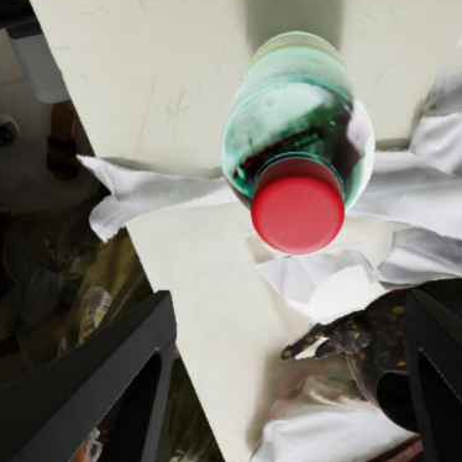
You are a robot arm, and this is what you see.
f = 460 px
Is the green water bottle near (283, 121) less than 150 millimetres away from the gripper tips or not? True or false?

True

What's the left-right, up-down, front-back correction to get the jaws on the spot at (283, 54), in millimetres? Number only. Count right and up and forward as positive.

[-3, +34, +142]

Relative to the gripper, how far over to the left or right is the white fabric scrap near (295, 279), in millimetres? Number only. Positive means right.

+11

find the forward offset of the white fabric scrap near (295, 279) from the fingertips along the gripper's axis
I need it in millimetres. Number only.

233

